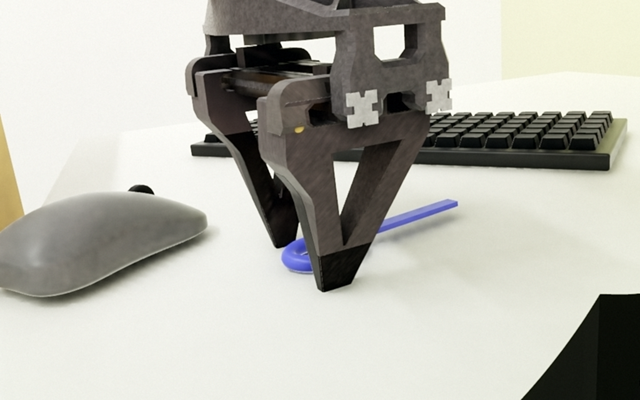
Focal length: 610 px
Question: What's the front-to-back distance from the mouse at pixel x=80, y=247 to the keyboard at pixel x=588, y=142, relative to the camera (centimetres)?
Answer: 12.8

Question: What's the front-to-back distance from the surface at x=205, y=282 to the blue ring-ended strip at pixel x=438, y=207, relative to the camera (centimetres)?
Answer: 4.7

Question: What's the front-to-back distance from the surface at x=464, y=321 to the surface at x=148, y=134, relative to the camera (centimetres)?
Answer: 51.0

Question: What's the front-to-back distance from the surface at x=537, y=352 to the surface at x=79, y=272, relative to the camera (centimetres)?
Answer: 7.4

